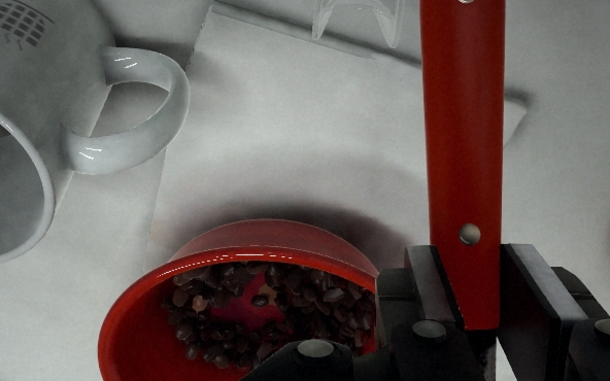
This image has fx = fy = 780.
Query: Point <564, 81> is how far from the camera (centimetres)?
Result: 33.7cm.
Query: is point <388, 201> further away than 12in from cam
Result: Yes.
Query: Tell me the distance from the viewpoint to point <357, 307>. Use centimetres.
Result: 41.3cm.
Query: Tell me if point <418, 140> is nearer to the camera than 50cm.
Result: Yes.
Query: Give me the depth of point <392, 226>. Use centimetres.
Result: 38.7cm.
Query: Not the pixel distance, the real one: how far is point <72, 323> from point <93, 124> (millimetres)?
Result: 181mm.
